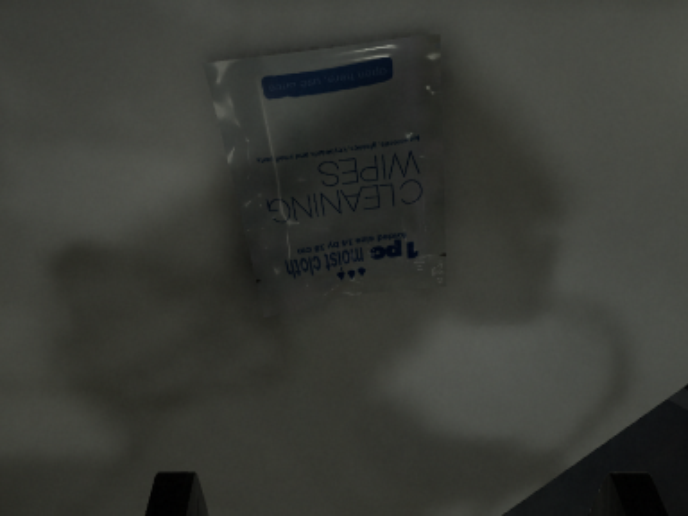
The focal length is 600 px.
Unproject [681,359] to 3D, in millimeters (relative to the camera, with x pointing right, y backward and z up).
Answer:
(120, -216, -36)

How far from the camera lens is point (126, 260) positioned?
0.186 metres

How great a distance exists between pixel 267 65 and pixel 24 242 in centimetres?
9.4

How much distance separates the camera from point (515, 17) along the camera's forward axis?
0.475ft

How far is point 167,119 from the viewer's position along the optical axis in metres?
0.159

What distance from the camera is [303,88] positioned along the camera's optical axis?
0.496ft

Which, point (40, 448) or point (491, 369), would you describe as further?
point (40, 448)

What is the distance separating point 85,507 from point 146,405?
0.077 metres

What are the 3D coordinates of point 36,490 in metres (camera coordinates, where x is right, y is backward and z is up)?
(-0.130, -0.256, -0.098)

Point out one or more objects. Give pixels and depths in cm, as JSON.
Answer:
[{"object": "white sachet", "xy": [350, 142], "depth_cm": 16.0}]

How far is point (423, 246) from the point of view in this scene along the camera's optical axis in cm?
18.2

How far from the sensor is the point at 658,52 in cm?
15.1

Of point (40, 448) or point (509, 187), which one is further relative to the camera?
point (40, 448)

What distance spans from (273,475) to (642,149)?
0.185 meters

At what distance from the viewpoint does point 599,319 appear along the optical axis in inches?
8.01

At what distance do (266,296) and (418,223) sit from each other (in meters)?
0.052

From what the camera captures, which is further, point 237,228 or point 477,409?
point 477,409

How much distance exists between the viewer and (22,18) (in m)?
0.143
